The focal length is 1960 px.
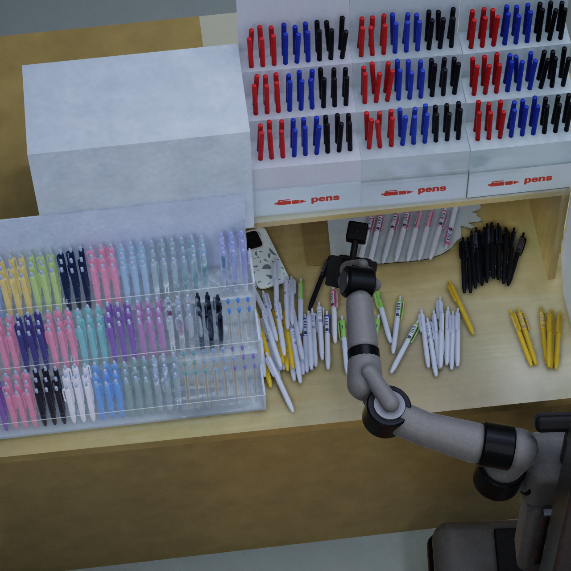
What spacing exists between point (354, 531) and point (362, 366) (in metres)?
0.964

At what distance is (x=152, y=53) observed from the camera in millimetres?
3772

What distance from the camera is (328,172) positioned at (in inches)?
150.85

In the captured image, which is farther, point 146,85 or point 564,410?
point 564,410

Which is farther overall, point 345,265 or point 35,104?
point 345,265

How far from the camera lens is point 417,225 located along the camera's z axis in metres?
4.277

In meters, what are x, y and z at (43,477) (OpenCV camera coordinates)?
(-0.529, 0.418, 4.274)

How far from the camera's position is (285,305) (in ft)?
13.630

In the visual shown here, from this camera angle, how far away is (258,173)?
12.506ft

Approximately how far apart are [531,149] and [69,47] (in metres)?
1.030

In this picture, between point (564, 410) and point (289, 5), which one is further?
point (564, 410)

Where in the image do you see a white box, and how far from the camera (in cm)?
(155, 140), 365.3 cm

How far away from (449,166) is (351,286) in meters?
0.306

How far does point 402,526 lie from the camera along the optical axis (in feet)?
15.356

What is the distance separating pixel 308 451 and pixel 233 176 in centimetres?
81.1

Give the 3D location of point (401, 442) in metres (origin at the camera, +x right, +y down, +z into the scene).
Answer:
(0.257, 0.348, 4.341)

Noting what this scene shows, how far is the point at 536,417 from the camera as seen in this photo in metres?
3.758

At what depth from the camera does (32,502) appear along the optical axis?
436.3cm
